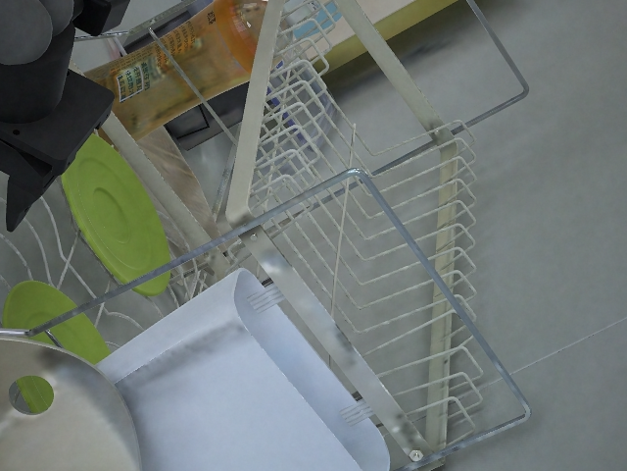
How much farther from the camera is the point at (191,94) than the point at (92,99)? 0.40 metres
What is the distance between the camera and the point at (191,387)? 1.24 metres
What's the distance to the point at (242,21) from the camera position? 1.64 metres
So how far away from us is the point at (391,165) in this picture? 1.66 metres
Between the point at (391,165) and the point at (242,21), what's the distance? 0.15 metres
